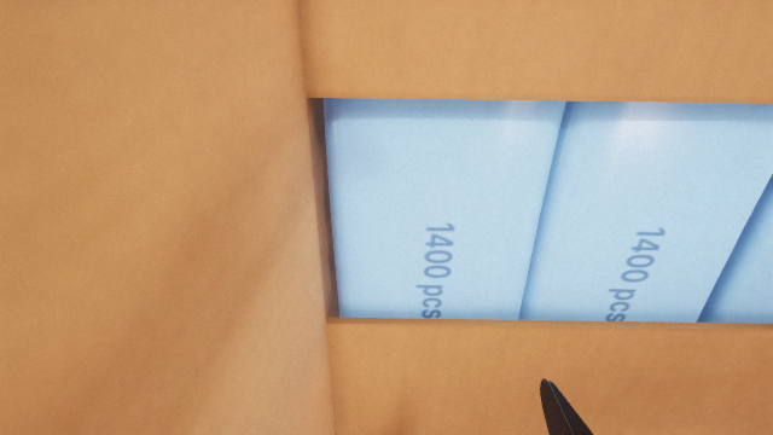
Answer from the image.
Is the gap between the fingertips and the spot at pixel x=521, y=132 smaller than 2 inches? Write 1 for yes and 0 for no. 0
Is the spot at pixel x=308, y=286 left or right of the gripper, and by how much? left 0.8 inches
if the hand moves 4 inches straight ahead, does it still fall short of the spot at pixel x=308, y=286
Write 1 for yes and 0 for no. 0
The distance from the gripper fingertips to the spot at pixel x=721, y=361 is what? 7.5 inches
